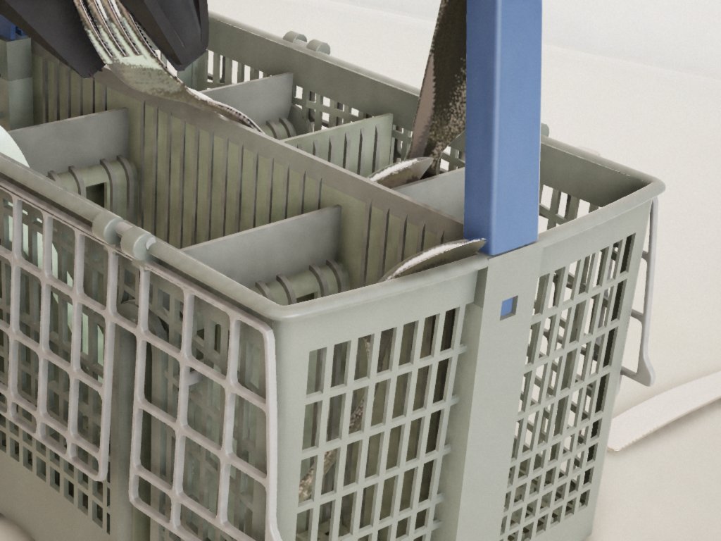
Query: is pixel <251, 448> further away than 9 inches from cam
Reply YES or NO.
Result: YES.
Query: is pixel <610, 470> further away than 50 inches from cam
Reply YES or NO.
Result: NO.
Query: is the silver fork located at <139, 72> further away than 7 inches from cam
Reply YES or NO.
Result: YES.
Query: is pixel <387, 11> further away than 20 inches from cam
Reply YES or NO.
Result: YES.
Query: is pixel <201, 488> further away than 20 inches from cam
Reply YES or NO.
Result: NO.
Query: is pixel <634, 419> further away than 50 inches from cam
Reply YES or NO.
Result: NO.
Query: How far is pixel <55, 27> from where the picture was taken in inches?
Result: Around 18.2 inches.
